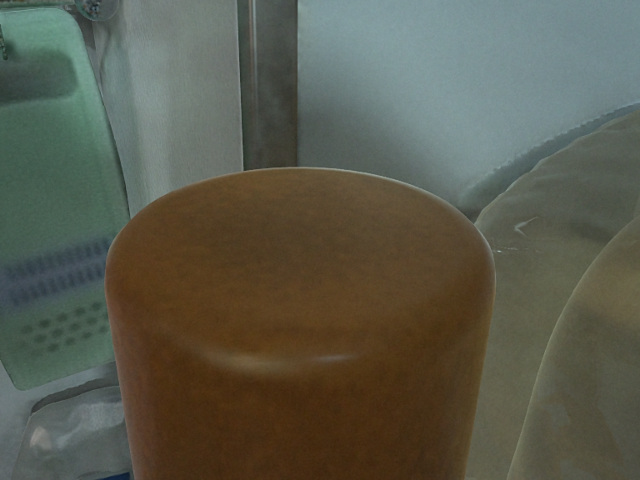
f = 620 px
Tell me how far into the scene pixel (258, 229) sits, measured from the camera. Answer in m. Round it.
0.05 meters or so.
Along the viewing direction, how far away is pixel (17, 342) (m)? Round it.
Approximately 0.43 meters.
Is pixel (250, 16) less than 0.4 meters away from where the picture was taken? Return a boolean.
true
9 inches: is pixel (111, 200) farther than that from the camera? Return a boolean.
true
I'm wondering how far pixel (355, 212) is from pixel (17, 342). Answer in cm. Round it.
It comes to 44 centimeters.
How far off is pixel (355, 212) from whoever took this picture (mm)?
I'd say 54 millimeters.
